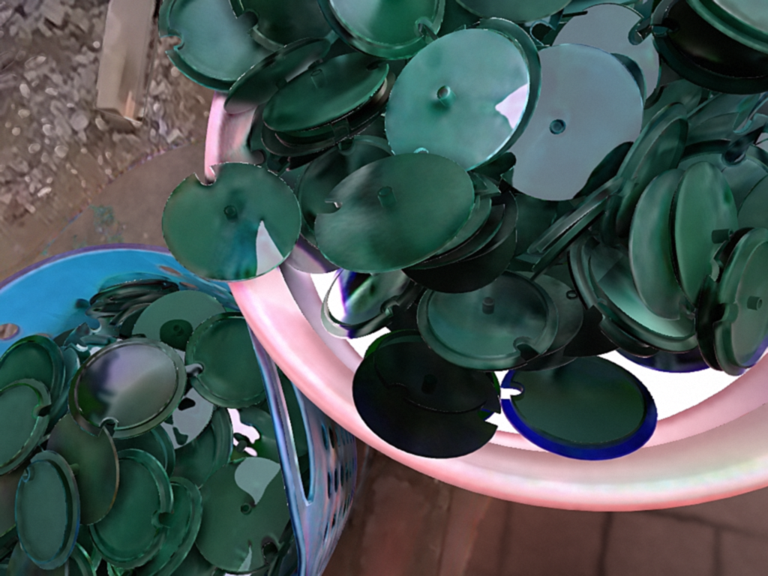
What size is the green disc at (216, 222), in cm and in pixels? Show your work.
Actual size ≈ 7.7 cm
Endpoints: (162, 222), (301, 222)
Apparent size = 301 - 162 = 139 px
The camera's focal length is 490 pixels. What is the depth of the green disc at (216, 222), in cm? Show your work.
Depth = focal length * actual size / apparent size = 490 * 7.7 / 139 = 27.1 cm
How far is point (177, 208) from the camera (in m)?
0.281
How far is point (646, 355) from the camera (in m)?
0.256
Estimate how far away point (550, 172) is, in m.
0.264
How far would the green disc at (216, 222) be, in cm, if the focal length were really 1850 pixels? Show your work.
Depth = focal length * actual size / apparent size = 1850 * 7.7 / 139 = 102.5 cm
